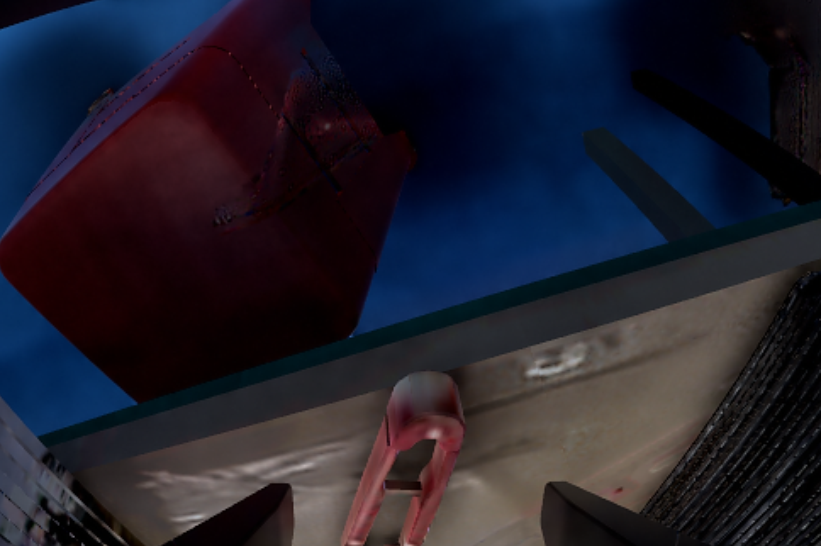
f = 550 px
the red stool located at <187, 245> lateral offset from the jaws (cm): left: 16.6
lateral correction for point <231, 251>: left
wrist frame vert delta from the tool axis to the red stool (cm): up: 4.0
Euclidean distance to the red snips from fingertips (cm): 2.0
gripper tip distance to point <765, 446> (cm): 9.1
